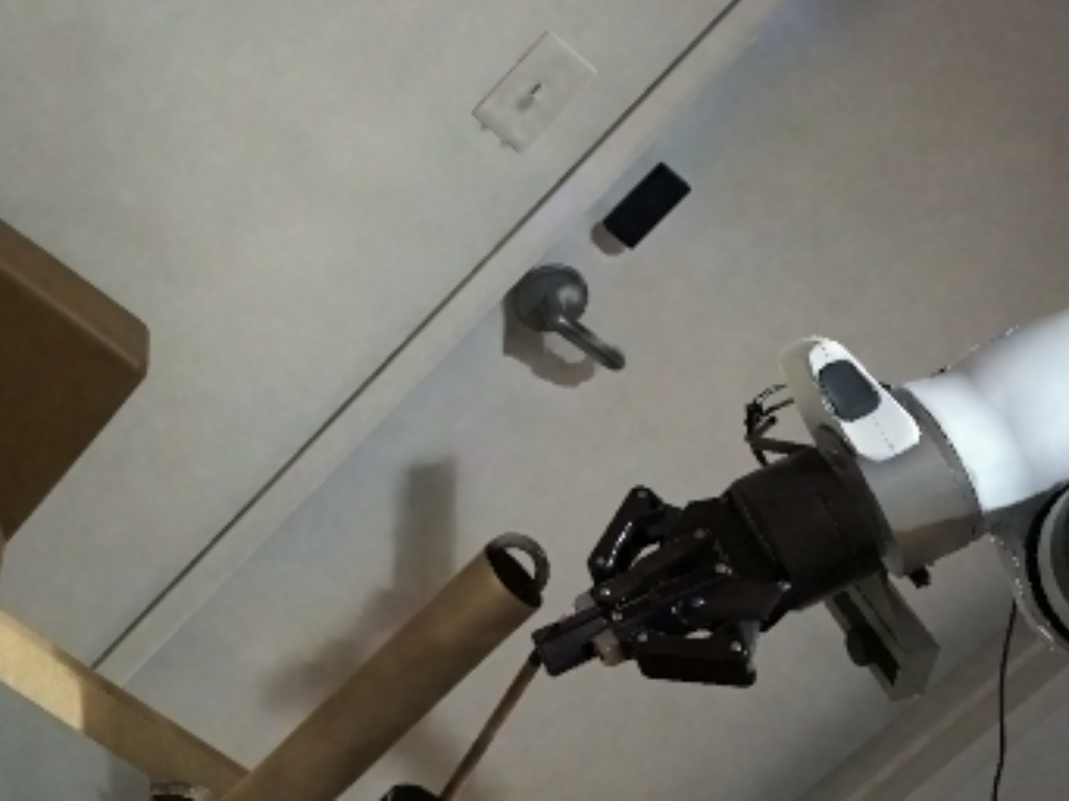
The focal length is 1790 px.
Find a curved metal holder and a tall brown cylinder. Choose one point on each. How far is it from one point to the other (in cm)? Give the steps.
Curved metal holder: at (511, 539), depth ≈ 106.2 cm
Tall brown cylinder: at (389, 677), depth ≈ 106.9 cm
Offset in the image plane ≈ 11.0 cm
Depth offset = 106.9 − 106.2 = 0.7 cm
Distance = √(offset in the image plane² + depth offset²) = √(11.0² + 0.7²) = 11.0 cm
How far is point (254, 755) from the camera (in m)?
2.34
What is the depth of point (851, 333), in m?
2.11
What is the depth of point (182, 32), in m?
1.82
